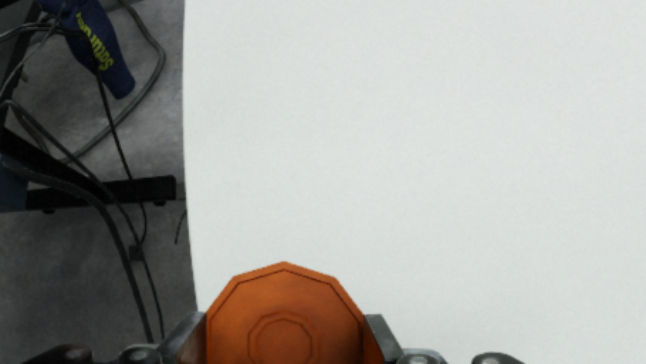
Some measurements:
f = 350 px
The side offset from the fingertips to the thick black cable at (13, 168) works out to 29.2 centimeters to the left.
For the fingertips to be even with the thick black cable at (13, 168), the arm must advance 15.1 centimeters.
